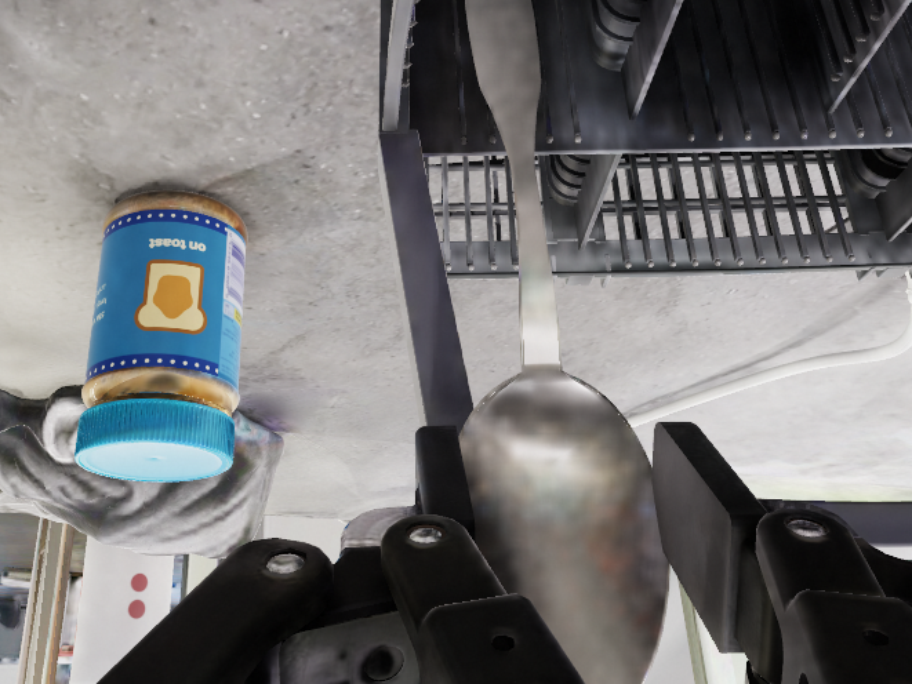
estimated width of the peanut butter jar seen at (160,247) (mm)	70
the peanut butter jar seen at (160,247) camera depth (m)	0.44
